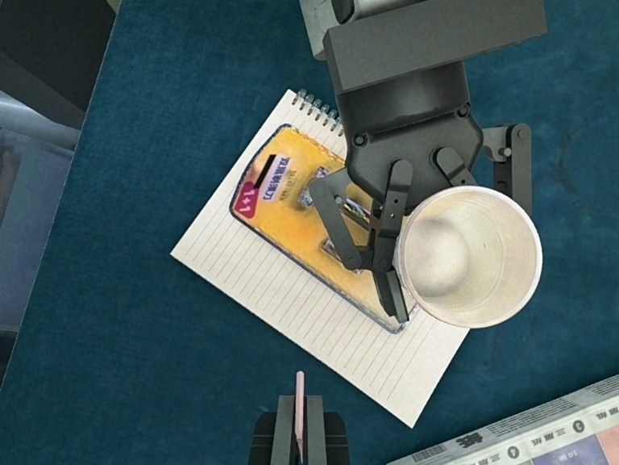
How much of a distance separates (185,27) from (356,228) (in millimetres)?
247

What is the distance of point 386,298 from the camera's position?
0.28 m

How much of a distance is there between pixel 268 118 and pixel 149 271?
0.563 feet

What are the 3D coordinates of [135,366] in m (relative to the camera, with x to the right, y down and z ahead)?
(-0.151, 0.116, 0.387)

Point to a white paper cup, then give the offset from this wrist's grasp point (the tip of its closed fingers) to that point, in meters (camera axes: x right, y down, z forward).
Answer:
(476, 277), offset (0.109, -0.038, 0.135)

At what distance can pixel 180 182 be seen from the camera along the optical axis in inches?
15.90

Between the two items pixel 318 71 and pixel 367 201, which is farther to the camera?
pixel 318 71

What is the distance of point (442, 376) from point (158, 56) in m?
0.39

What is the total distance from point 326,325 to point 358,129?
18.9 centimetres

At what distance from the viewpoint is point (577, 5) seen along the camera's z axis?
417 millimetres

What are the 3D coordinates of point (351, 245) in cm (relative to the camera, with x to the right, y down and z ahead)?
(2.6, 0.8, 27.1)

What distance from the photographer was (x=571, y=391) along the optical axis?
14.98 inches

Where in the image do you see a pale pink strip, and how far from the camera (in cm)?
[299, 439], 14.1 cm

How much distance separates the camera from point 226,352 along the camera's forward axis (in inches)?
15.26

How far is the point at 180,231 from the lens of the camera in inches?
15.71

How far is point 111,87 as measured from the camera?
1.358ft

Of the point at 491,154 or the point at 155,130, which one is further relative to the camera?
the point at 155,130

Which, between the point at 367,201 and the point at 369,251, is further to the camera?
the point at 367,201

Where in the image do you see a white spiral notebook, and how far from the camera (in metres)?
[243,268], 0.386 metres

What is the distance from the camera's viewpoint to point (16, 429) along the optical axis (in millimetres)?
383
